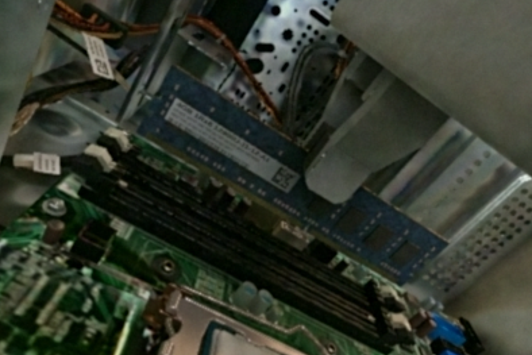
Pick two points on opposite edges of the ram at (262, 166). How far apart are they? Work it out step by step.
Physical size ≈ 13.3 cm
Edges: (154, 97), (422, 268)
Apparent size = √((422 − 154)² + (268 − 97)²) = 318 px
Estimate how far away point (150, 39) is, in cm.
32.4
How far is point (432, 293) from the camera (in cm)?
27.3
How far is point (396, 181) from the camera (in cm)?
23.4
